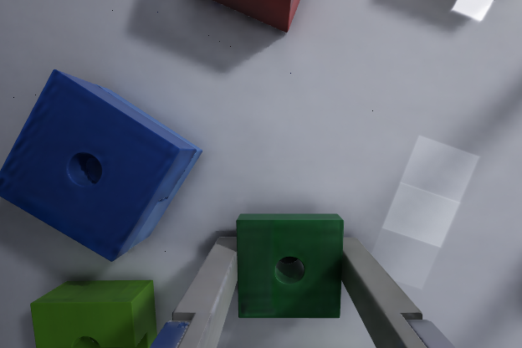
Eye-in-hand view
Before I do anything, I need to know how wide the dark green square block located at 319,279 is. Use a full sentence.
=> To fit around the dark green square block located at 319,279, the fingers should spread 59 mm.
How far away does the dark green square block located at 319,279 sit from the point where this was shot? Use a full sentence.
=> From where the picture was taken, the dark green square block located at 319,279 is about 110 mm away.
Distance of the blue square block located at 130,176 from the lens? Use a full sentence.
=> The distance between the camera and the blue square block located at 130,176 comes out to 95 mm.
